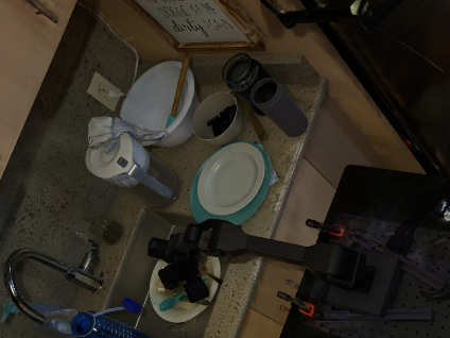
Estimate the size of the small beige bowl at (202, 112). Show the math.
True span ≈ 15.4 cm
Endpoints: (199, 139), (237, 101)
Apparent span = √((237 - 199)² + (139 - 101)²) = 54 px
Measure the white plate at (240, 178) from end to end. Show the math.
True span ≈ 22.2 cm
Endpoints: (202, 207), (258, 151)
Apparent span = √((258 - 202)² + (207 - 151)²) = 79 px
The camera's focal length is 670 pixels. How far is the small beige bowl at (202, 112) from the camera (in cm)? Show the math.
Depth = focal length × true span / apparent span = 670 × 15.4 / 54 = 191.1 cm
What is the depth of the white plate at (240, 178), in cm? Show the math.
Depth = focal length × true span / apparent span = 670 × 22.2 / 79 = 188.3 cm
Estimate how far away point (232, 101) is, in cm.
195.3
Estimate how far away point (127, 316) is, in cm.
210.0
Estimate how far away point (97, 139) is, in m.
1.797
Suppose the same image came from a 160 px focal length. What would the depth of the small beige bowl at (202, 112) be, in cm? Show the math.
Depth = focal length × true span / apparent span = 160 × 15.4 / 54 = 45.6 cm
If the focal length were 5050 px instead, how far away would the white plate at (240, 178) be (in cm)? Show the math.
Depth = focal length × true span / apparent span = 5050 × 22.2 / 79 = 1419.1 cm
